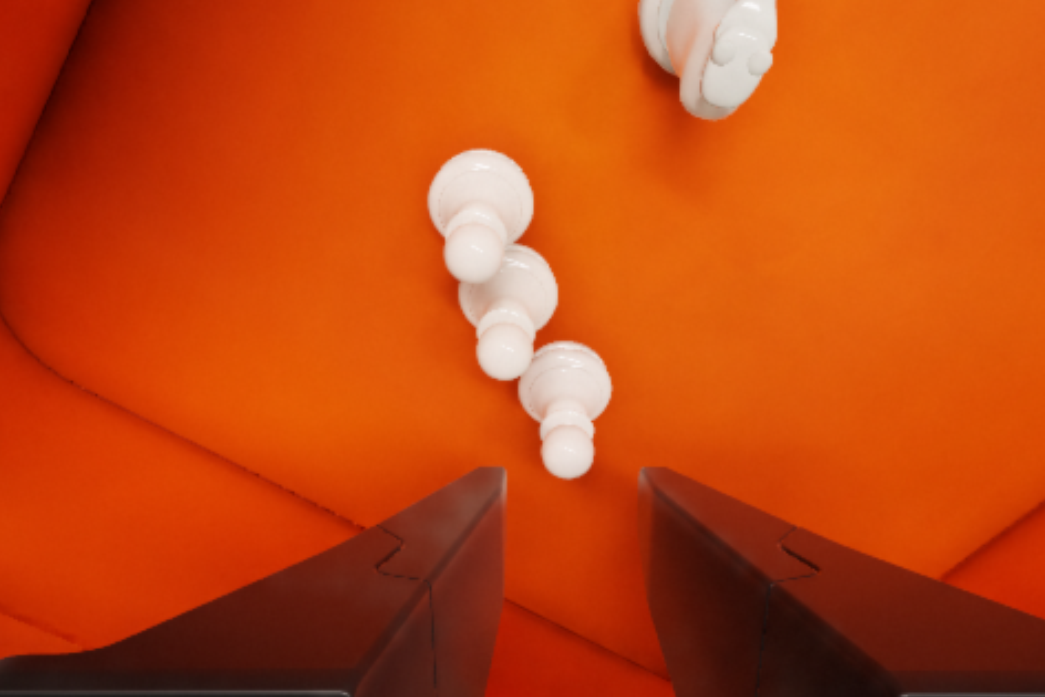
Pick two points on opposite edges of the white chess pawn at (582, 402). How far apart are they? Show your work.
Physical size ~ 1.4 cm
Endpoints: (536, 420), (610, 392)
Size in pixels = sqrt((610 - 536)**2 + (420 - 392)**2) = 79 px
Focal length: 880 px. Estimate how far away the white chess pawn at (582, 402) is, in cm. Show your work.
Depth = focal length * physical size / size in pixels = 880 * 1.4 / 79 = 15.6 cm
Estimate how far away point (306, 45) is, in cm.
12.5
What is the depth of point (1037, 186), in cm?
13.6
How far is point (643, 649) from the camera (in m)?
0.192
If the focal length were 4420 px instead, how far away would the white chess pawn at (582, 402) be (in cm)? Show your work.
Depth = focal length * physical size / size in pixels = 4420 * 1.4 / 79 = 78.3 cm
